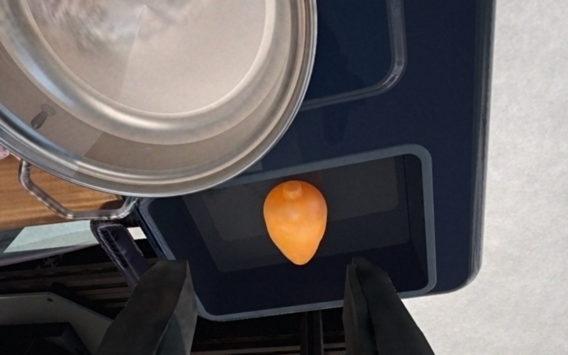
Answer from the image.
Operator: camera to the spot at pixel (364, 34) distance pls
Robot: I'd estimate 5.3 inches.
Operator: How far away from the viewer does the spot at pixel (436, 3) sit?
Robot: It's roughly 5.2 inches from the lens.
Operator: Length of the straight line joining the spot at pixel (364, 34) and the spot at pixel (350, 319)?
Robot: About 3.7 inches apart.
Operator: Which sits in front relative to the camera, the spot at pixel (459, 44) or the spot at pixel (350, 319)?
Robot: The spot at pixel (350, 319) is closer to the camera.
